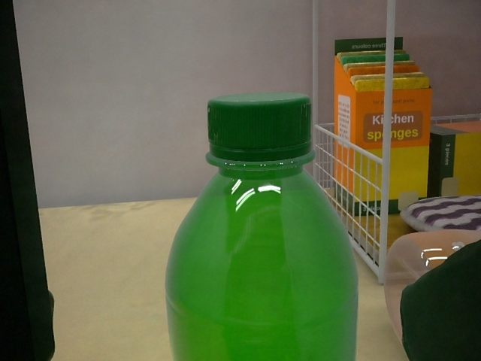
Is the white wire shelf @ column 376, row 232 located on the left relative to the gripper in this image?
No

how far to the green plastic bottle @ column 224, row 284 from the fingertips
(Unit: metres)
0.009 metres

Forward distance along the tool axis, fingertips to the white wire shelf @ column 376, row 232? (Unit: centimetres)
25.9 centimetres

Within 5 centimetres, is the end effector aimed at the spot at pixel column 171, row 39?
No

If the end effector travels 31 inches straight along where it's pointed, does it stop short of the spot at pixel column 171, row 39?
No

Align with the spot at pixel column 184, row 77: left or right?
Left

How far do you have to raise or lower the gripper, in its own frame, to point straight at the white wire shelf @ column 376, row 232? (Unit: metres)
Down: 0.092 metres

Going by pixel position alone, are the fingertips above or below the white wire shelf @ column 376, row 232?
Below

